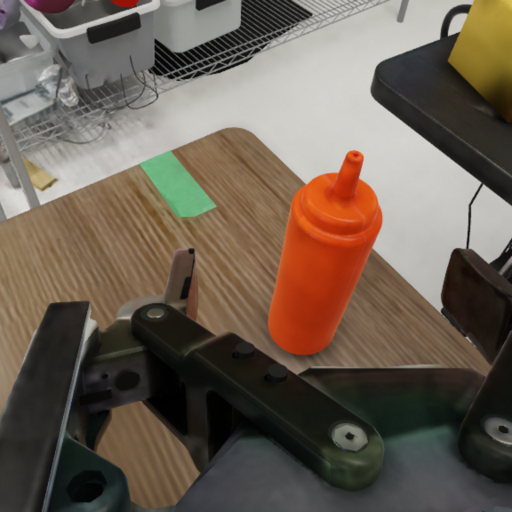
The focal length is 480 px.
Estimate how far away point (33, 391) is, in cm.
8.5
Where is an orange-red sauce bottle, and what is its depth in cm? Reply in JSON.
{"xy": [316, 230], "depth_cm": 17.0}
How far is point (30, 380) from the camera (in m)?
0.09
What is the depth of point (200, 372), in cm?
9.5
